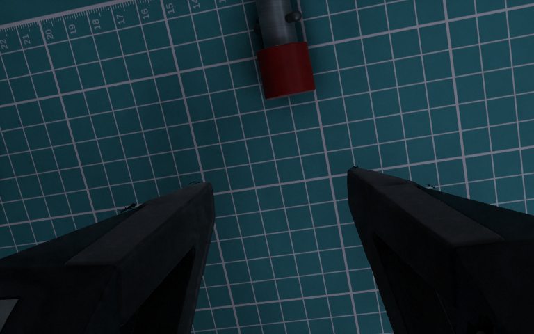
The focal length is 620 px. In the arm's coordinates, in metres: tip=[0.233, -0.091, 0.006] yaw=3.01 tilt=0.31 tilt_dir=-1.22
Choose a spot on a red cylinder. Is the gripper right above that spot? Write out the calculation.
Red cylinder: at (291, 68)
Spot straight below the gripper: (302, 128)
Gap right in the image ~ 0.000 m
Gap up in the image ~ 0.025 m
Image right, in the arm's axes = (cos(yaw), sin(yaw)) = (cos(3.01), sin(3.01)) = (-0.991, 0.131)
Image up, in the arm's axes = (-sin(yaw), cos(yaw)) = (-0.131, -0.991)
Move = gap right * image right + gap up * image up = 0.000 * (-0.991, 0.131) + 0.025 * (-0.131, -0.991) = (-0.003, -0.025) m
Goal = tip + move = (0.233, -0.091) + (-0.003, -0.025) = (0.230, -0.116) m
Distance to move = sqrt((-0.003)**2 + (-0.025)**2) = 0.025 m
Lined up (within 0.02 m)? 0.025 >= 0.02, so no
